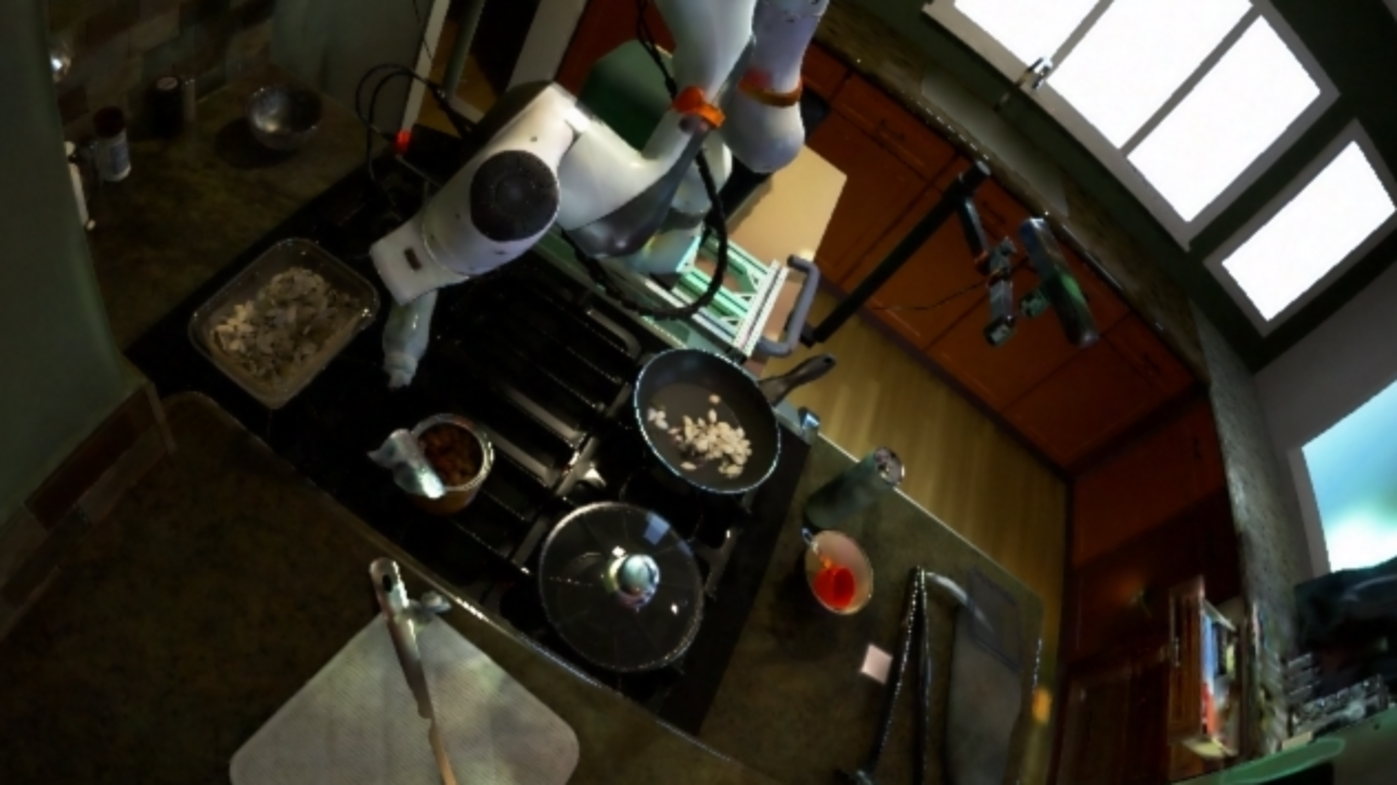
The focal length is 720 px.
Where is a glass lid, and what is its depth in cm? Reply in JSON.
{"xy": [602, 589], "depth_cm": 70.3}
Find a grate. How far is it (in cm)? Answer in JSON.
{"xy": [584, 308], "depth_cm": 97.4}
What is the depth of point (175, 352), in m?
0.714
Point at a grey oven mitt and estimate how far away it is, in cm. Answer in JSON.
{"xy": [989, 708], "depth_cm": 84.8}
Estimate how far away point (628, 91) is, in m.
1.170
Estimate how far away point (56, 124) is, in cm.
24.9
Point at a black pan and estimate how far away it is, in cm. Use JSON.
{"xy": [677, 370], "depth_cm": 91.7}
